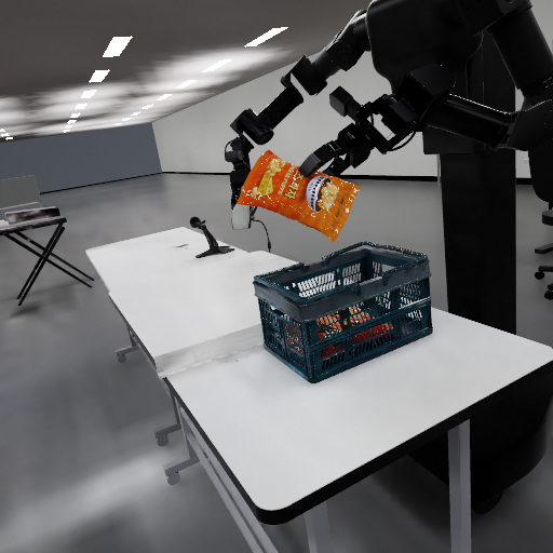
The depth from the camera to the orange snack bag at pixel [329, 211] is 0.91 m.
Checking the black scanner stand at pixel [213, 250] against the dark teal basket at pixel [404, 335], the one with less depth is the dark teal basket.
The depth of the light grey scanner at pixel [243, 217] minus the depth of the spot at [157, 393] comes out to -0.79 m.
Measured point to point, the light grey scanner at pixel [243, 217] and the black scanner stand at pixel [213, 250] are 0.50 m apart.
